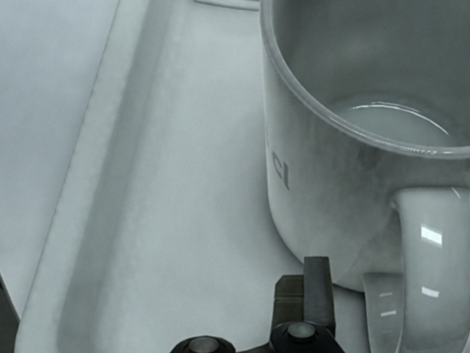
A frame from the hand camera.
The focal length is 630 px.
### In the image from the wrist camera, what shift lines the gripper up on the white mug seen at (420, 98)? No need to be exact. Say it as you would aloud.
right by two centimetres, up by four centimetres

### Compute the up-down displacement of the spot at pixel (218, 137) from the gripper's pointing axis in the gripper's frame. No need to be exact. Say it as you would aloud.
up by two centimetres

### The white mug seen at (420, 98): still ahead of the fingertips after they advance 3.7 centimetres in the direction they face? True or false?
true

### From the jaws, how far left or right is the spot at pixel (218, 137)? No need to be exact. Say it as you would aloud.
left by six centimetres

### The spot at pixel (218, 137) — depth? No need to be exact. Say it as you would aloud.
twenty-five centimetres

